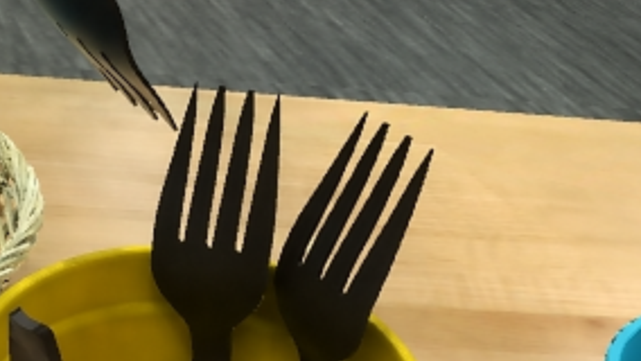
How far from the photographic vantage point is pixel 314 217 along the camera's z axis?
24.9 centimetres

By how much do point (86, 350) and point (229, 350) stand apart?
0.030 metres

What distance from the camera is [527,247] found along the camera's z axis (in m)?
0.546

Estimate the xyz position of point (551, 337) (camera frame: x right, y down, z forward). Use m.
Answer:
(0.088, 0.060, 0.489)

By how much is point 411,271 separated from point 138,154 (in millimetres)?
135

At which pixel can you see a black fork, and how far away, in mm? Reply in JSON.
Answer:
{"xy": [233, 292], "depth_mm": 254}

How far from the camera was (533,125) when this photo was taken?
0.656 m

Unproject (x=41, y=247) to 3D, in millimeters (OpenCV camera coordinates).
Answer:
(-108, 26, 479)

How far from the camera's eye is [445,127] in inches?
25.02

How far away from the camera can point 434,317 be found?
48.7 cm

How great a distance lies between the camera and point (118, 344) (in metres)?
0.265

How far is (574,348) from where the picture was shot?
48.5 cm

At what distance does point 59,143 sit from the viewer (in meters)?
0.552

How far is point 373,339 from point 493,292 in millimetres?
265
